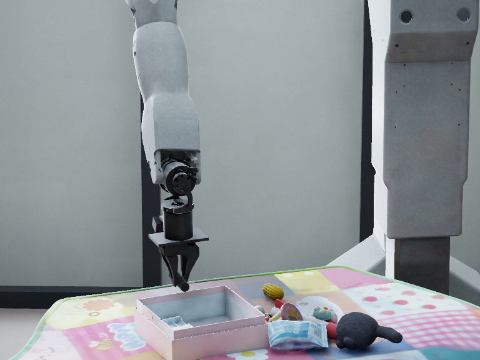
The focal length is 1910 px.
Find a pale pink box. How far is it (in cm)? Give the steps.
Position in the image: (250, 337)
Endpoints: (134, 331), (268, 347)
Size in the image = sqrt((268 - 134)**2 + (347 - 331)**2) = 135 px
Real size ~ 27.5 cm
Depth = focal length * real size / size in the image = 1910 * 27.5 / 135 = 389.1 cm
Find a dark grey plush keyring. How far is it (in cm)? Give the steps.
Position in the image: (363, 325)
Endpoints: (336, 330), (396, 330)
Size in the image = 396 - 336 = 60 px
Real size ~ 11.7 cm
Depth = focal length * real size / size in the image = 1910 * 11.7 / 60 = 372.4 cm
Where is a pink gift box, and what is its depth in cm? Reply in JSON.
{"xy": [200, 306], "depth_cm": 381.8}
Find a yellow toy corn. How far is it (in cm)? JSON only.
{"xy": [272, 292], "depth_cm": 392.1}
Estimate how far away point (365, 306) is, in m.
3.91
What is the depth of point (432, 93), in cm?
402.9
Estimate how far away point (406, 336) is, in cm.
373.0
